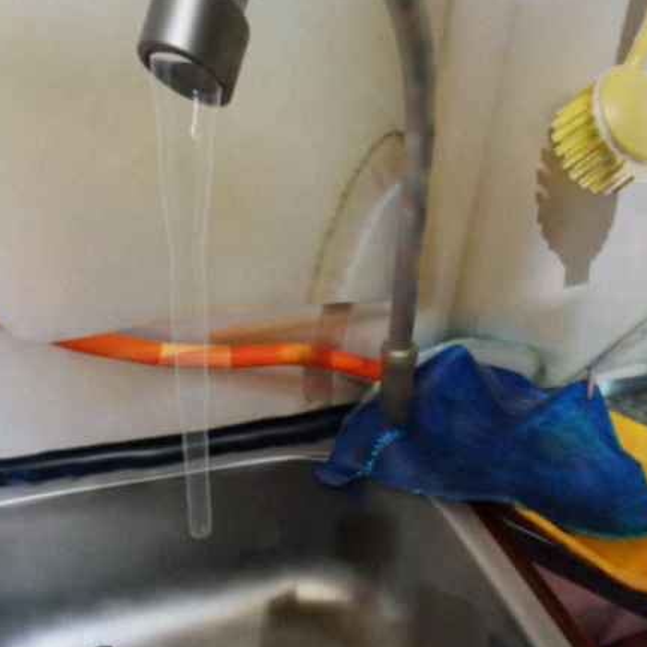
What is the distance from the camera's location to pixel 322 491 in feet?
1.04

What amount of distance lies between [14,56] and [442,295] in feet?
0.93

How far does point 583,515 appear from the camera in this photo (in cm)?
25.2

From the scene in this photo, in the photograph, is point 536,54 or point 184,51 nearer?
point 184,51

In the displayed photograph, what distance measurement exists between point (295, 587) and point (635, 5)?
501 millimetres

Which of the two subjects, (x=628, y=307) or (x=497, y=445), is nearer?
(x=497, y=445)

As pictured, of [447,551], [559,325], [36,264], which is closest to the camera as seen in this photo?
[36,264]

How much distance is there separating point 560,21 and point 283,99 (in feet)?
0.64

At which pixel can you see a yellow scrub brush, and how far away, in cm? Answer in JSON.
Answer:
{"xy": [605, 117], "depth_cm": 24.3}

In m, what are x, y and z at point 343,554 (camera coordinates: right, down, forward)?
(0.019, 0.199, 0.329)

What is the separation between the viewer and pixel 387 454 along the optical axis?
0.949 feet

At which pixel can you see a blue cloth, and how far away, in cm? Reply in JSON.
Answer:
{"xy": [533, 444], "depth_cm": 29.4}

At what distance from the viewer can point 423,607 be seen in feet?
0.90

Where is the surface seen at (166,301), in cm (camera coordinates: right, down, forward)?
(-8.9, -1.1, 24.1)

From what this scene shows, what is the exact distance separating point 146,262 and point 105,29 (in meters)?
0.10

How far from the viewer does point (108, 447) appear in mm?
299

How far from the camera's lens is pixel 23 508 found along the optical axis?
27.3cm

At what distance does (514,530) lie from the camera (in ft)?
0.87

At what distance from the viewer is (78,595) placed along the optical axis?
0.30 metres
